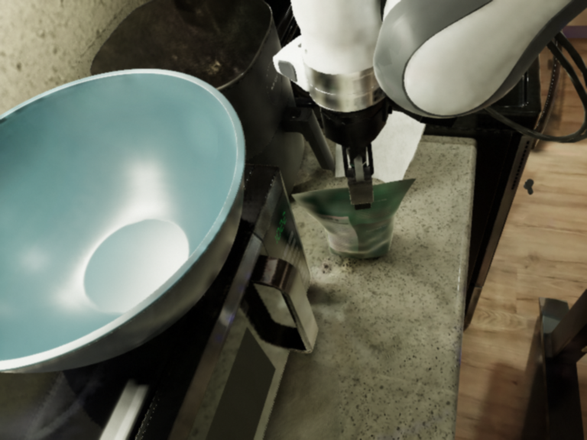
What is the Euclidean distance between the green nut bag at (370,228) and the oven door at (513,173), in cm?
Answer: Approximately 41.8 cm.
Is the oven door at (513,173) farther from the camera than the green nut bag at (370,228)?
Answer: Yep.
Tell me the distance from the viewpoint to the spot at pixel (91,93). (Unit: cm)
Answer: Approximately 44.6 cm.
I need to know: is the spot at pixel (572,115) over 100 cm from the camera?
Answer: Yep.
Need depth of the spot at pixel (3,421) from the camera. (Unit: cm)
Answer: Approximately 37.8 cm.
